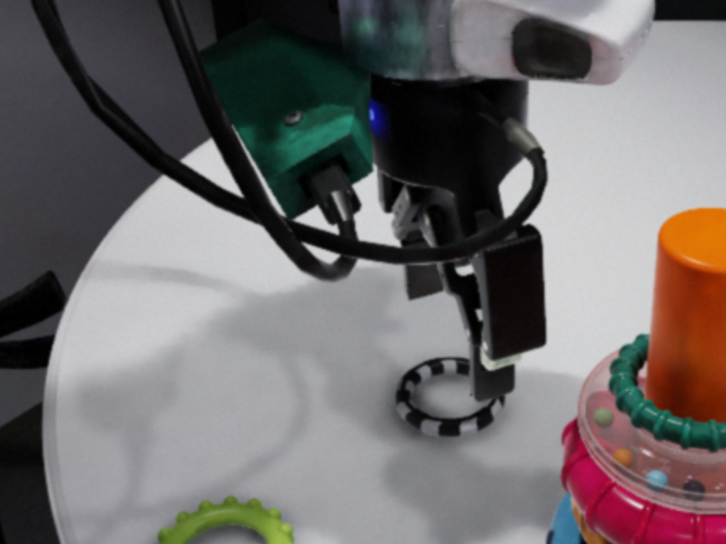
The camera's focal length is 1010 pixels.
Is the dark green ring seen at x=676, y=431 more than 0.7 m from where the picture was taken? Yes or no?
No
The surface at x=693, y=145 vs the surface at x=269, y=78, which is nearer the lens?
surface at x=269, y=78
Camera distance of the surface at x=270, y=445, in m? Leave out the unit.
0.543
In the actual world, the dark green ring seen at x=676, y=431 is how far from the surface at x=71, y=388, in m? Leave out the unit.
0.370
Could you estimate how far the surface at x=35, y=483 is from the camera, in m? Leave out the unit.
2.047
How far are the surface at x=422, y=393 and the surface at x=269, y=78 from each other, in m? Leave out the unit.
0.222
